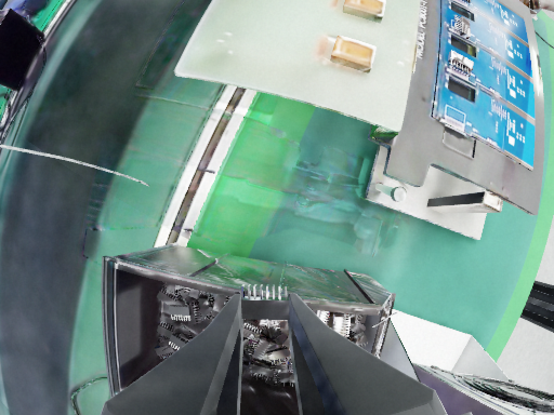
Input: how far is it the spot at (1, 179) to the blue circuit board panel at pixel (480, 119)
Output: Roughly 70.7 centimeters
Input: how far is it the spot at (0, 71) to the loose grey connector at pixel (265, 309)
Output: Roughly 59.9 centimeters
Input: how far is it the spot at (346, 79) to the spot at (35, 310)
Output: Roughly 55.7 centimeters
